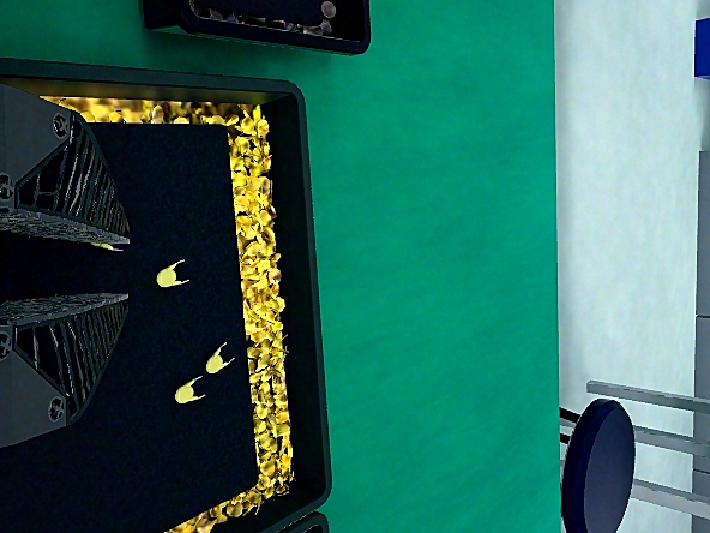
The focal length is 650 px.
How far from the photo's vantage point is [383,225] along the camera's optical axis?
0.357 metres

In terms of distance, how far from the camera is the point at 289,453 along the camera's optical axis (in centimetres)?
28.7

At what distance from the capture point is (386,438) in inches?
14.50

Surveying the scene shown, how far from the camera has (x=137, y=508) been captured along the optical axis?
22.6 cm

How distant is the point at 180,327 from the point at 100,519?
0.229 feet

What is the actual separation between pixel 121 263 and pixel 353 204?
0.478 ft

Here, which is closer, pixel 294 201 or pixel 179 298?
pixel 179 298

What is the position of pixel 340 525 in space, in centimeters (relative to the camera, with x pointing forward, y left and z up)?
(34.2, 0.8, -13.7)

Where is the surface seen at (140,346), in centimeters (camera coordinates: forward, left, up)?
(22.5, 7.5, -2.8)

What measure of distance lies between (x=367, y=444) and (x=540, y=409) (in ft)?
0.695

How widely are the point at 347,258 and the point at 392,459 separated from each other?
0.123 meters

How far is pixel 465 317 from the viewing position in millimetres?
425

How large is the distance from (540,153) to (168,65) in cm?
32.0

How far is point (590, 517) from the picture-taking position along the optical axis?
1.362 metres

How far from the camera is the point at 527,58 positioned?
1.540ft

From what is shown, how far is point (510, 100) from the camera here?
45.4cm

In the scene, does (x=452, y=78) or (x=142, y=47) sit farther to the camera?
(x=452, y=78)

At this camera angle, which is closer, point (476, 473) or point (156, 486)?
point (156, 486)

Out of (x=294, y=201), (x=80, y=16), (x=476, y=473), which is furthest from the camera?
(x=476, y=473)

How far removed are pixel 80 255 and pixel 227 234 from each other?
0.193 feet

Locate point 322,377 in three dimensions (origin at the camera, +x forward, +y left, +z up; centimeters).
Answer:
(27.5, 1.4, -4.7)

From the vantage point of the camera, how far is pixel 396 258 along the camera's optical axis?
14.44 inches

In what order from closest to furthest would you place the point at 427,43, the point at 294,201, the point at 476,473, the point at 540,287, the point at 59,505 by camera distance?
the point at 59,505, the point at 294,201, the point at 427,43, the point at 476,473, the point at 540,287
